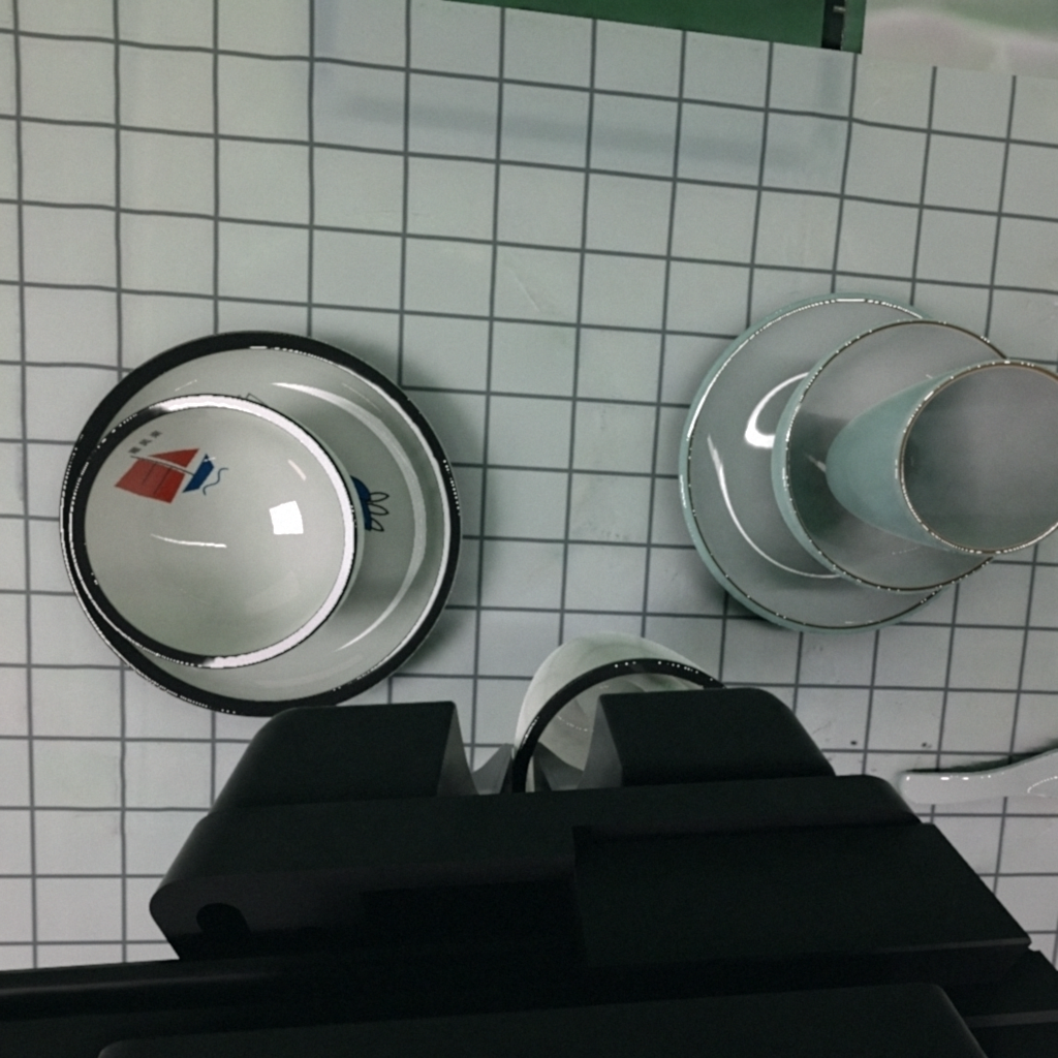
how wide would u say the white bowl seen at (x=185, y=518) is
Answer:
The width across the white bowl seen at (x=185, y=518) works out to 114 mm.
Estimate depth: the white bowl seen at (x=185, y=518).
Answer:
The depth of the white bowl seen at (x=185, y=518) is 219 mm.
